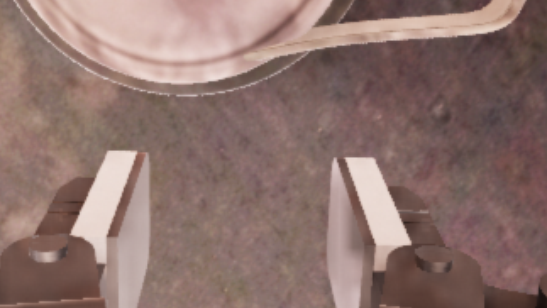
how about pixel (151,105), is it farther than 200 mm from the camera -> Yes.
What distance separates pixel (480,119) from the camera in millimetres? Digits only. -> 283
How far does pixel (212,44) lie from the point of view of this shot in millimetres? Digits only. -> 200
